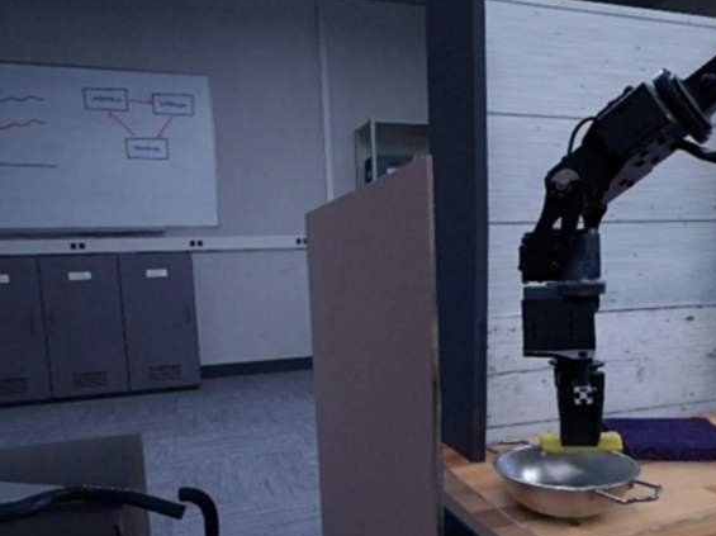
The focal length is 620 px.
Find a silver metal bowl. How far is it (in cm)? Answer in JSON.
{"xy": [581, 475], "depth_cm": 46.2}
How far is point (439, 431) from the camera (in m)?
0.414
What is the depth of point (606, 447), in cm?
41.2
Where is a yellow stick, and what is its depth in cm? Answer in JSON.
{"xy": [549, 440], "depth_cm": 41.8}
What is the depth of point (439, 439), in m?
0.415
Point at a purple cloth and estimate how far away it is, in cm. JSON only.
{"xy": [705, 433], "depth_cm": 55.3}
